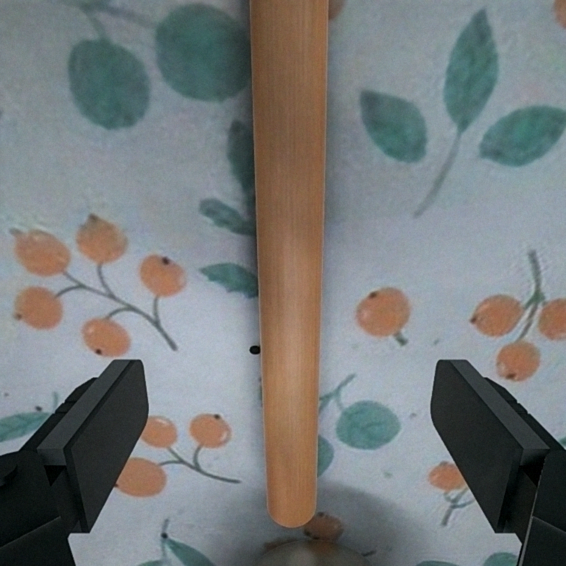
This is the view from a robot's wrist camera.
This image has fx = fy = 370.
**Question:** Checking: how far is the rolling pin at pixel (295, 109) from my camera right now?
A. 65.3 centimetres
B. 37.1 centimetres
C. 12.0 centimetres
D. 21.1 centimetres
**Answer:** C. 12.0 centimetres

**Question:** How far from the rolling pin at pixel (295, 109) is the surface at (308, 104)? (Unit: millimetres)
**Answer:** 5 millimetres

